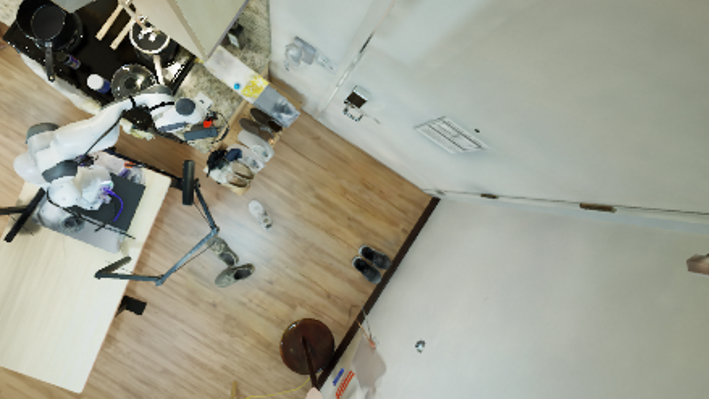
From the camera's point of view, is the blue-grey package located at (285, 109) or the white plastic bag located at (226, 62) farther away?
The blue-grey package lies farther out.

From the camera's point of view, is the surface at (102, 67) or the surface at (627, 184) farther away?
The surface at (102, 67) lies farther out.

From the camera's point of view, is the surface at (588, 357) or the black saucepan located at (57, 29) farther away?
The black saucepan located at (57, 29) lies farther out.

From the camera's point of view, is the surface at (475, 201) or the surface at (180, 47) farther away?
The surface at (475, 201) lies farther out.

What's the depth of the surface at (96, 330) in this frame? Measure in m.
About 1.77 m.

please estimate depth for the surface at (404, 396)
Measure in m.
It's about 1.87 m away.

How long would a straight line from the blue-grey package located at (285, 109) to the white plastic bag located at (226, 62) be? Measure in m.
That's roughly 0.45 m.

